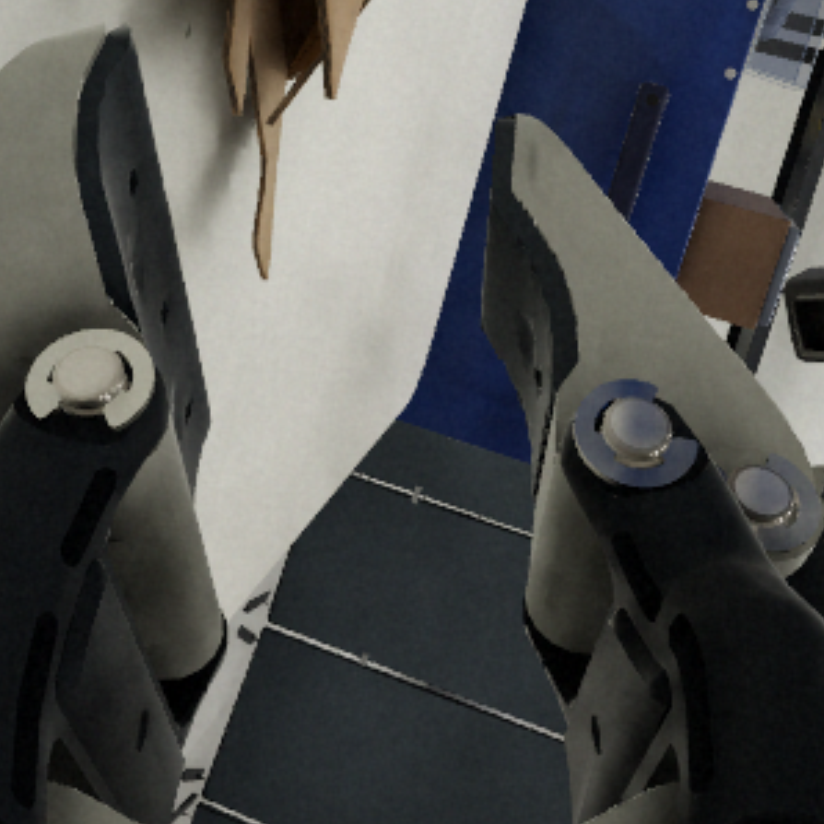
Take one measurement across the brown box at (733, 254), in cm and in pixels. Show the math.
Actual size ~ 6.1 cm
Edges: (688, 240), (773, 268)
Size in the image = sqrt((773 - 688)**2 + (268 - 240)**2) = 89 px
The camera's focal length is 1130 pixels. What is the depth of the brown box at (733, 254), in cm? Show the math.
Depth = focal length * actual size / size in the image = 1130 * 6.1 / 89 = 77.4 cm
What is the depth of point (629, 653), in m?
0.075
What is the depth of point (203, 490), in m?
0.320
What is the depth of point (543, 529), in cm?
9.5
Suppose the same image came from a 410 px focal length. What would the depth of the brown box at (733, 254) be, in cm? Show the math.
Depth = focal length * actual size / size in the image = 410 * 6.1 / 89 = 28.1 cm
